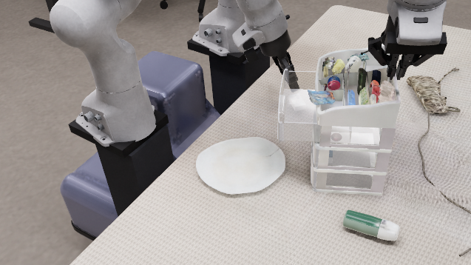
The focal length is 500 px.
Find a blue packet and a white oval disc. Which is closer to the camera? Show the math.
Blue packet: pixel (313, 95), depth ≈ 98.4 cm
White oval disc: pixel (217, 166), depth ≈ 118.3 cm
Depths: 98.4 < 118.3
Closer: blue packet
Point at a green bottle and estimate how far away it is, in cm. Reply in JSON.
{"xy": [366, 227], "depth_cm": 97.5}
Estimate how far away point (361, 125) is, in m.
0.956
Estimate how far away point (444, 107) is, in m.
1.245
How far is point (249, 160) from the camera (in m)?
1.191
